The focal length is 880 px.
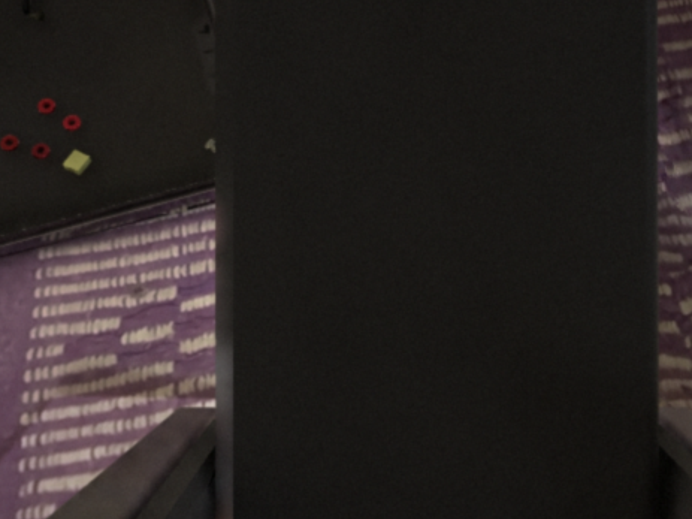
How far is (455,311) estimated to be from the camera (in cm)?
7.2

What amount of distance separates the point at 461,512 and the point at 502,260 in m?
0.02

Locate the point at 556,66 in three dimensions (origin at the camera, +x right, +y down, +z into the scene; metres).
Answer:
(0.017, -0.016, 0.070)

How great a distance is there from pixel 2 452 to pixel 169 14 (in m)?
0.14

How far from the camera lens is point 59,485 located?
0.23 metres

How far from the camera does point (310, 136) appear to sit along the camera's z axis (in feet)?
0.23

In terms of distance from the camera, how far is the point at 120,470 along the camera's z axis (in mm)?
71

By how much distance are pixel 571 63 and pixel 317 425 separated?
0.118 ft

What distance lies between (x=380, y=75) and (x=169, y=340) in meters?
0.18

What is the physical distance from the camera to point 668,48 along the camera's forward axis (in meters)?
0.29

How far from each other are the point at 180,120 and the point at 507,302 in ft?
0.69

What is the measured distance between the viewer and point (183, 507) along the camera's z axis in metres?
0.07

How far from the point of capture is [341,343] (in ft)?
0.24

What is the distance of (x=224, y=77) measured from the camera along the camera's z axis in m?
0.07

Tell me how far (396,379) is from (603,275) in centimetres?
1.9

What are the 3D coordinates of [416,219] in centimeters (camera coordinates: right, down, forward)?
(0.6, -0.3, 7.1)

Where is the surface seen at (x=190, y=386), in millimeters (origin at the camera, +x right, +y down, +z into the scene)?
(-41, 33, 238)

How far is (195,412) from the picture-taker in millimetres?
88
